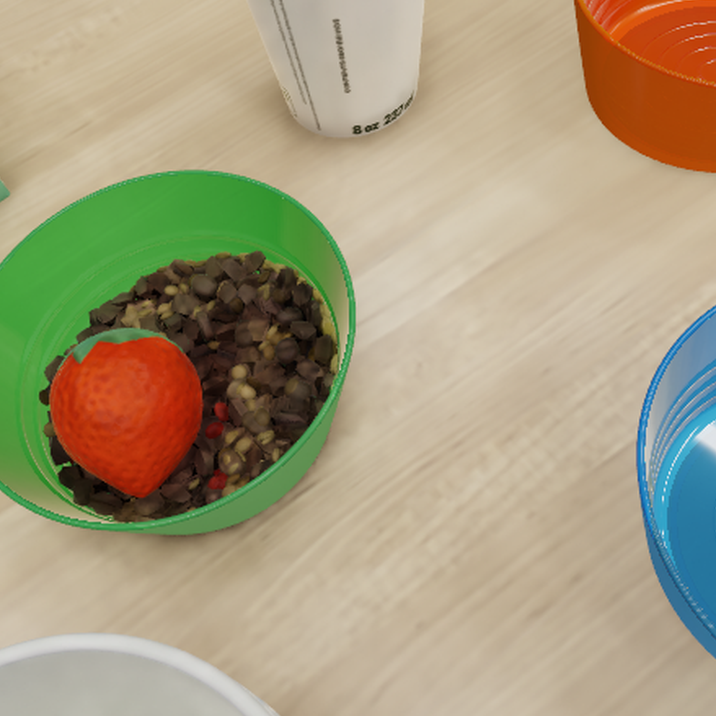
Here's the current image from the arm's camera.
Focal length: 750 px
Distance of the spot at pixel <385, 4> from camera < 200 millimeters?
No.
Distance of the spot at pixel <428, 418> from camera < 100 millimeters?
No.
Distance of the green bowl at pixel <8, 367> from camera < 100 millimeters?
No.
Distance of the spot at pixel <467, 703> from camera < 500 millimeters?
Yes.
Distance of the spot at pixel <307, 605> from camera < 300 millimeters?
Yes.
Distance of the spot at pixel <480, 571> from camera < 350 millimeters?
Yes.
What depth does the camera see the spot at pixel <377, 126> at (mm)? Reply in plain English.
The spot at pixel <377, 126> is at a depth of 307 millimeters.
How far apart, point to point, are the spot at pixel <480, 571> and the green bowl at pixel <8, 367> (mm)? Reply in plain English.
The green bowl at pixel <8, 367> lies at a distance from the spot at pixel <480, 571> of about 160 millimeters.
